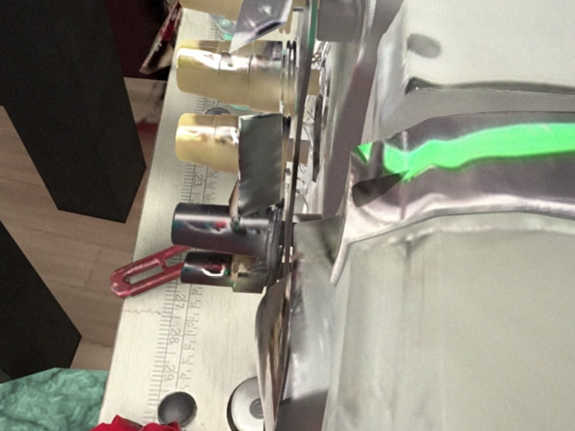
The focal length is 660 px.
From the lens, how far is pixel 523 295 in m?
0.151

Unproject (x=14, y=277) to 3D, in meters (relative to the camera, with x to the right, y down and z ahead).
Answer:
(-0.369, 0.084, 0.916)

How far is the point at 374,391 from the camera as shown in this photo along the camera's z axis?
148mm

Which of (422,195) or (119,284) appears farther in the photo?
(119,284)

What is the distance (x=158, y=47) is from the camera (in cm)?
120.1

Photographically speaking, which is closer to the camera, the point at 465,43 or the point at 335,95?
the point at 465,43

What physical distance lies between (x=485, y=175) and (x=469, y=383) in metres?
0.053

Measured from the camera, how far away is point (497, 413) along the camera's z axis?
13.7 centimetres

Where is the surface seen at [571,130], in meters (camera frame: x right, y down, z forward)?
(0.076, -0.023, 0.173)

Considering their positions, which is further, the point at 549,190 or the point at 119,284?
the point at 119,284

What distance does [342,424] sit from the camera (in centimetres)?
14.8

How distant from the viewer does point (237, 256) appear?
319 millimetres

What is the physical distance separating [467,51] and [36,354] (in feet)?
3.303

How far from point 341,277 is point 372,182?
0.031 metres

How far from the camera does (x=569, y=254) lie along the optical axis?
157 mm

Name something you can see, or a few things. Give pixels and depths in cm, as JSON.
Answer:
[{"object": "sewing machine tension knob", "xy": [228, 80], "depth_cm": 23.0}]

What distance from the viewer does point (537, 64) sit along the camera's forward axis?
0.181 metres

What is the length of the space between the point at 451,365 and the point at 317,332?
0.054 metres
